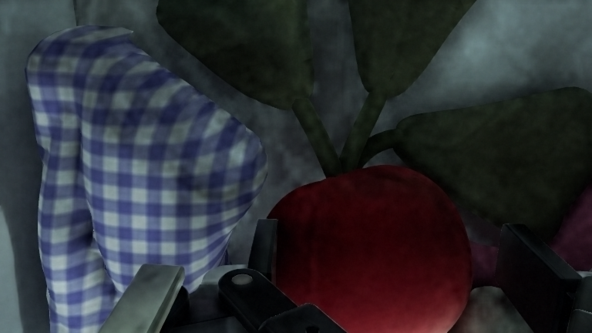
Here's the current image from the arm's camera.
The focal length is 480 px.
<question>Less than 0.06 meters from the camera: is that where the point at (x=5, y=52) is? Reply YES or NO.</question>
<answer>NO</answer>
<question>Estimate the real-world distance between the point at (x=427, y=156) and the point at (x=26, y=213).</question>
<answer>approx. 0.145 meters</answer>
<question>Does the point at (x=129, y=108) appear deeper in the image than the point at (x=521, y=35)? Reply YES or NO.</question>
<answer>NO</answer>
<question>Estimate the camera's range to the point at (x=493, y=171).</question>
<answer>approx. 0.188 meters</answer>
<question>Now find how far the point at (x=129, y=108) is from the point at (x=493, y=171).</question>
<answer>approx. 0.137 meters</answer>
